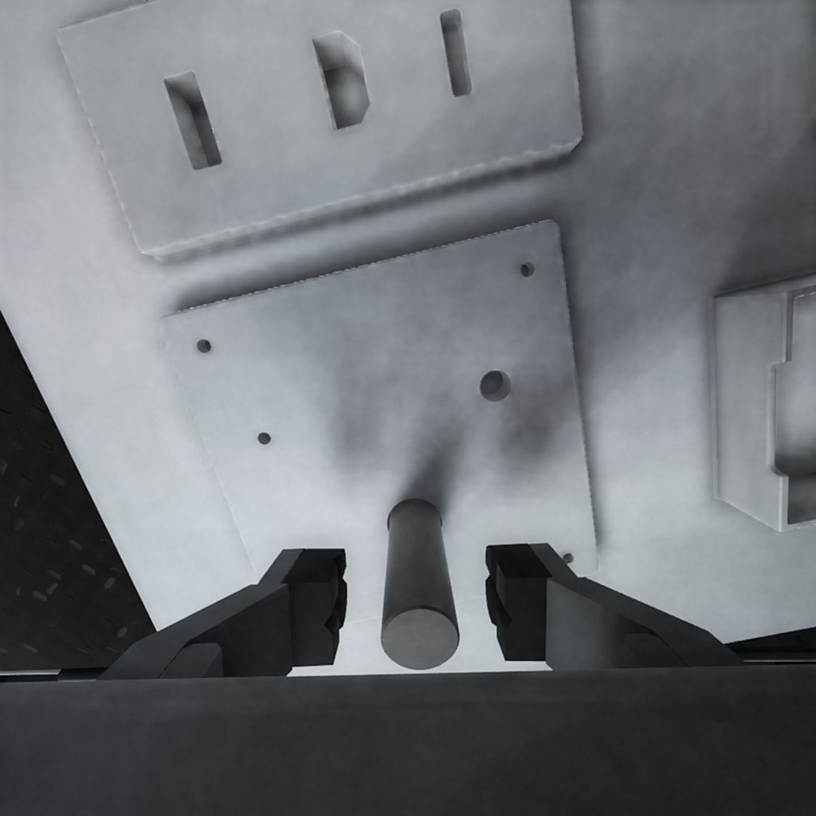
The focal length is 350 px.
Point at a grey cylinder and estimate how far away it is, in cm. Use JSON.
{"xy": [407, 595], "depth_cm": 7.1}
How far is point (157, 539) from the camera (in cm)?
11.9
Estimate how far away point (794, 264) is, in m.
0.100
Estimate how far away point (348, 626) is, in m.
0.128
